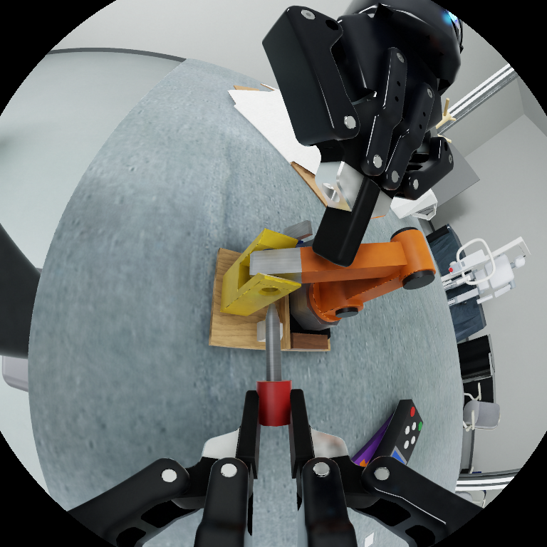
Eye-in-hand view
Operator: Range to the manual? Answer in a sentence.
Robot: From the viewpoint of this photo, the manual is 14.4 cm away.
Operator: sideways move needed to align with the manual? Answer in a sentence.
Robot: Measured left/right from the fingertips, the manual sits 8.6 cm to the right.
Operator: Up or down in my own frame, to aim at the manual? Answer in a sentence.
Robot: To face the manual head-on, the arm should shift in its camera frame down.
